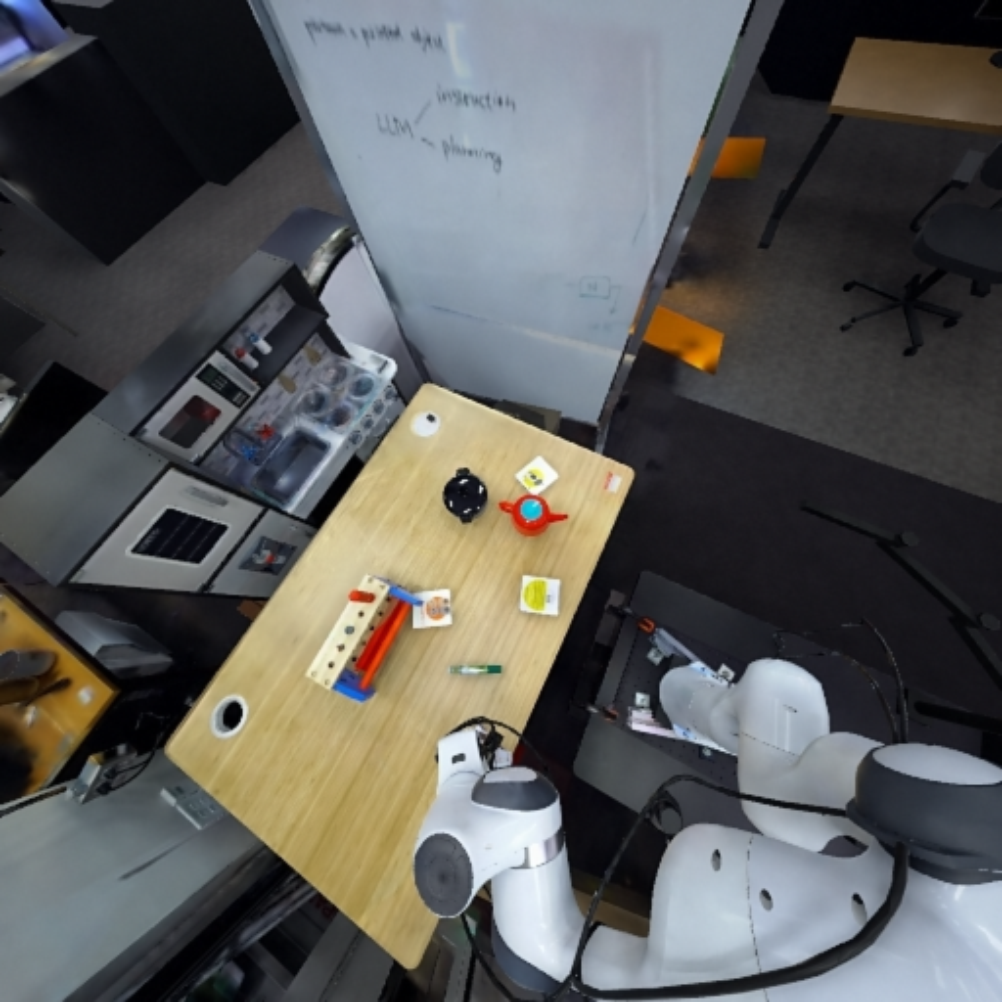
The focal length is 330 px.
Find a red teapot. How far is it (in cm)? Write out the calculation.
Position in the image: (531, 525)
Edge pixels: (523, 495), (543, 530)
Apparent span = √((543 − 523)² + (530 − 495)²) = 40 px
Physical span ≈ 10.7 cm
Depth = focal length × physical span / apparent span = 330 × 10.7 / 40 = 88.3 cm
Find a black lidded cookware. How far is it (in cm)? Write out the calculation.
Position in the image: (458, 488)
Edge pixels: (444, 495), (487, 495)
Apparent span = 487 − 444 = 43 px
Physical span ≈ 11.7 cm
Depth = focal length × physical span / apparent span = 330 × 11.7 / 43 = 89.8 cm
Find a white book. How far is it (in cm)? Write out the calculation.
Position in the image: (543, 588)
Edge pixels: (520, 592), (559, 597)
Apparent span = √((559 − 520)² + (597 − 592)²) = 39 px
Physical span ≈ 10.1 cm
Depth = focal length × physical span / apparent span = 330 × 10.1 / 39 = 85.5 cm
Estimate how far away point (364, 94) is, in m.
0.858
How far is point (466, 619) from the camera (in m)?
0.862
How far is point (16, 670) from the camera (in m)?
1.041
